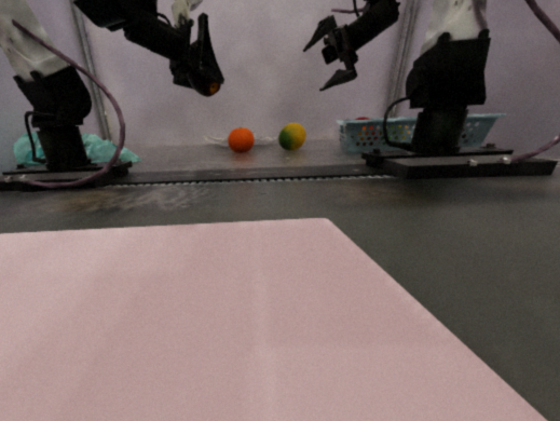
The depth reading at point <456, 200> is 0.301 m.
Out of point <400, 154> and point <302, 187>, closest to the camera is point <302, 187>.
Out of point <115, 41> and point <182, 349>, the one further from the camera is point <115, 41>.
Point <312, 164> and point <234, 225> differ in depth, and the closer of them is point <234, 225>.
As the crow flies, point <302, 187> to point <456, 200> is 0.155 m.
